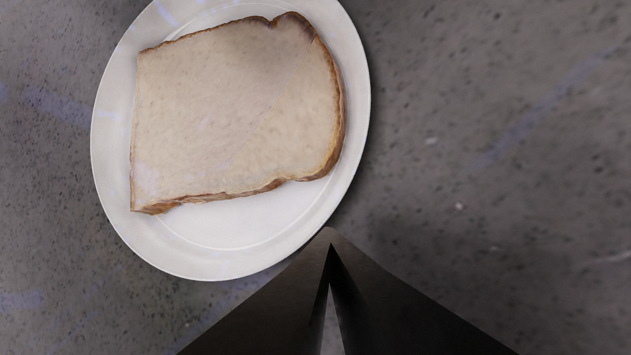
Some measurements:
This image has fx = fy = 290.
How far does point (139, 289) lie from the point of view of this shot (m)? 0.196 m
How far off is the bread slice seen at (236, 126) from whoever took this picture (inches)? 6.4 in
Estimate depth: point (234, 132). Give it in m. 0.162 m
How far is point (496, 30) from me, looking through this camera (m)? 0.145 m
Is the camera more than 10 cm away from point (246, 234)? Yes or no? Yes
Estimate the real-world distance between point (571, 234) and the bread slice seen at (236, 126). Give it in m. 0.169 m
